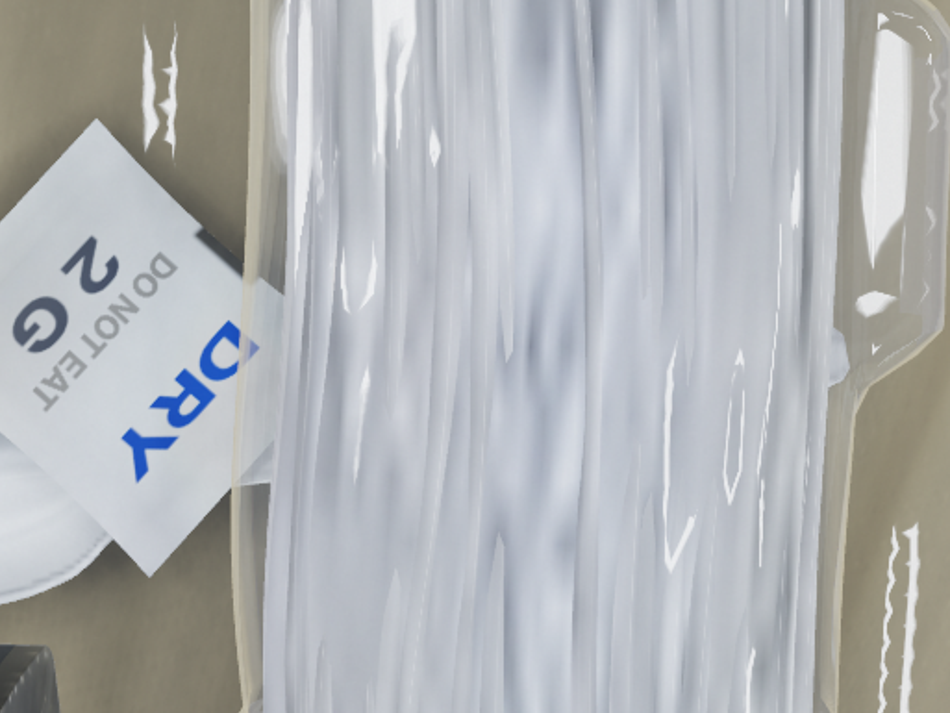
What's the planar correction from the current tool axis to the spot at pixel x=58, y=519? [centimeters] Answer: left: 6.6 centimeters, down: 1.1 centimeters
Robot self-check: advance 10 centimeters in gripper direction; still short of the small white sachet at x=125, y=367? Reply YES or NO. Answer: NO
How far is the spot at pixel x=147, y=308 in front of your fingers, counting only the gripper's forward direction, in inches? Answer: ~3.0 inches
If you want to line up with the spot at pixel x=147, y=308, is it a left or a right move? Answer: left
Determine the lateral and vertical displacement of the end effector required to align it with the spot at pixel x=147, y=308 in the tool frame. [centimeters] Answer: left: 5.2 centimeters, up: 1.8 centimeters
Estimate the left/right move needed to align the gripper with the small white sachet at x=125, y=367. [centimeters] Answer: left: 5.5 centimeters
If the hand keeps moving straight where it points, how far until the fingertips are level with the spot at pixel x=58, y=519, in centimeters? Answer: ~7.7 centimeters
